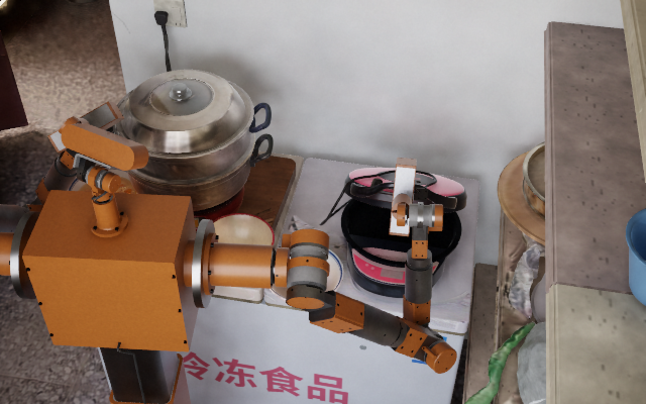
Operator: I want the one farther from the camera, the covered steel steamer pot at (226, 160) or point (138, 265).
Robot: the covered steel steamer pot at (226, 160)
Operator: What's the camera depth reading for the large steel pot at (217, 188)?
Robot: about 6.7ft
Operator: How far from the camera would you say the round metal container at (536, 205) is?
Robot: about 6.9ft
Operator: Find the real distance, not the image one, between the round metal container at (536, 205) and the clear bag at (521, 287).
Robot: about 0.7ft
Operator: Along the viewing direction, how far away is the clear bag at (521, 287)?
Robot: about 6.7ft
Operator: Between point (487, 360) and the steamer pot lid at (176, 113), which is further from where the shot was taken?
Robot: point (487, 360)
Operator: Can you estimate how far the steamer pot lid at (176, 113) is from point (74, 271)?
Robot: about 2.1ft
